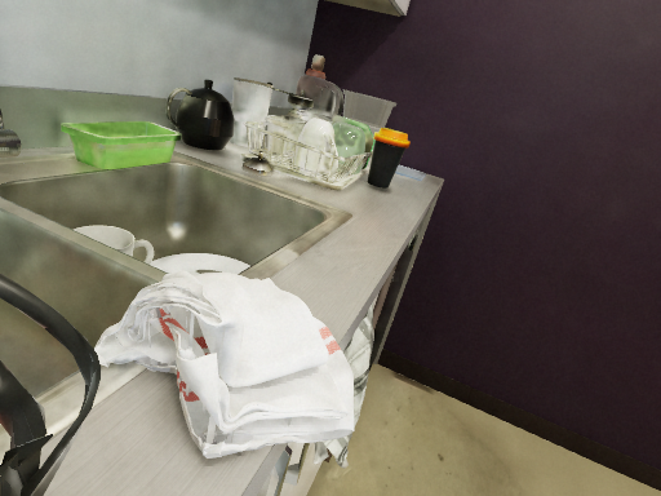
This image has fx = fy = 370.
<question>Guess how far the black teapot at pixel x=213, y=127 is from the lens. Tell me briefly.</question>
<answer>92.4 centimetres from the camera.</answer>
<question>What depth would a depth sensor at the camera report for the green container at pixel x=128, y=146? Answer in a sentence.</question>
<answer>The depth is 66.7 centimetres.</answer>
<question>Calculate the distance from the black cup at pixel x=394, y=147 to point x=598, y=43. Tell me briefly.</question>
<answer>Around 78.9 centimetres.</answer>
<question>How far are the black teapot at pixel x=213, y=127 and point x=169, y=315 from each other? Tell me briefly.</question>
<answer>Roughly 77.0 centimetres in a straight line.</answer>
<question>I want to know how far point x=122, y=114 is from the camera. Answer in a sentence.</question>
<answer>That's 80.5 centimetres.</answer>
<question>From the camera's point of view, which is nearer: the white dish rack at pixel x=307, y=173 or point x=607, y=252? Answer in a sentence.</question>
<answer>The white dish rack at pixel x=307, y=173 sits closer.</answer>
<question>How long would a straight line from the green container at pixel x=128, y=146 to point x=403, y=53 be? Tell me briefly.</question>
<answer>108.7 centimetres or so.</answer>
